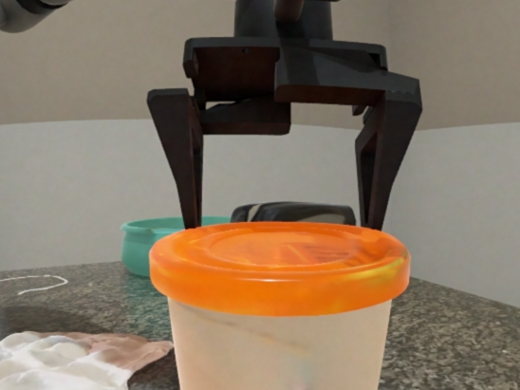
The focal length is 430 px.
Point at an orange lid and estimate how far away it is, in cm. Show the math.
Position in the image: (233, 258)
Opposite edges: (150, 269), (409, 269)
Span in pixels = 409 - 150 = 259 px
Physical span ≈ 8.0 cm
Distance = focal length · physical span / span in pixels = 430 · 8.0 / 259 = 13.3 cm
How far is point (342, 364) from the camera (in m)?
0.123
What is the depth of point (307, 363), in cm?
11.8
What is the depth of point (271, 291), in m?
0.107
